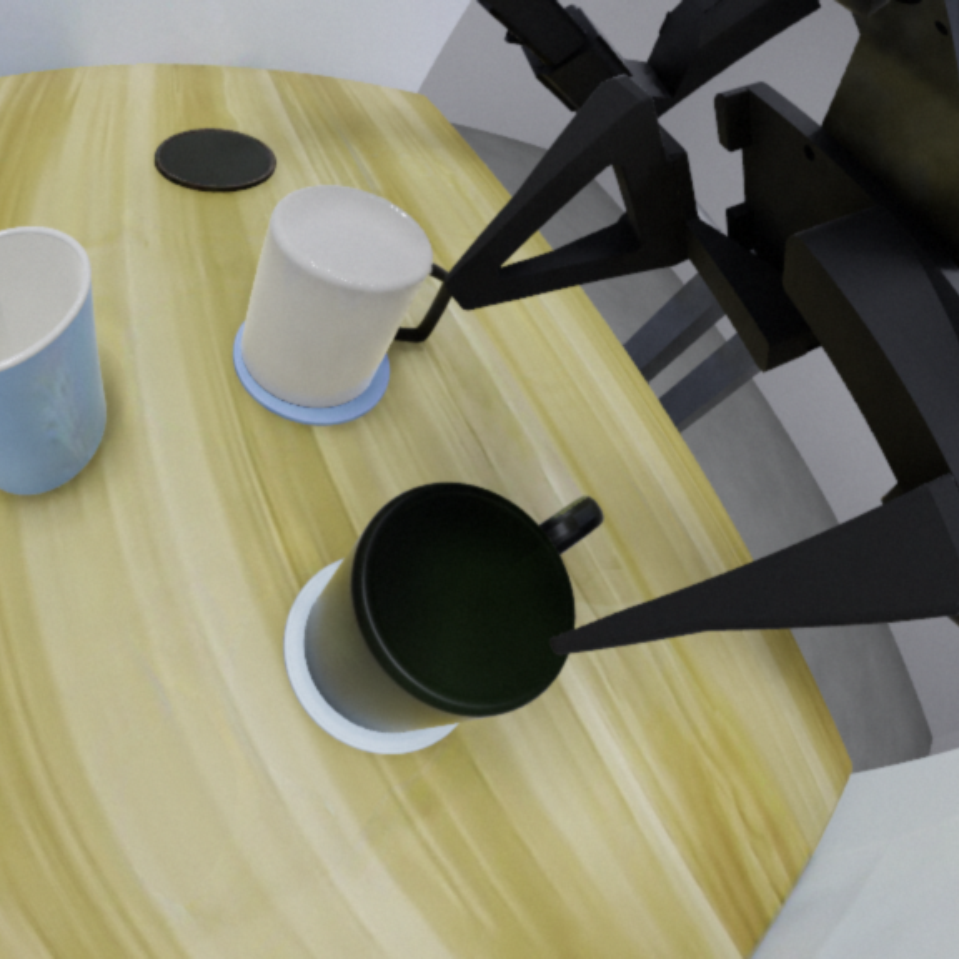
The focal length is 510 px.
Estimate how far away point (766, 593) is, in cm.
7.2
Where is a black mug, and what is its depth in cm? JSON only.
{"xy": [438, 591], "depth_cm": 15.4}
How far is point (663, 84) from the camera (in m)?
0.474
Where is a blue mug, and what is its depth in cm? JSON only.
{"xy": [19, 307], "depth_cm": 14.8}
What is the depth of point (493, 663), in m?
0.152
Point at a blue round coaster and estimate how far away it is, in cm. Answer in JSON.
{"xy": [310, 413], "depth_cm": 26.6}
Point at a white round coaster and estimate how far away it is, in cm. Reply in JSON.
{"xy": [293, 623], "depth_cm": 21.0}
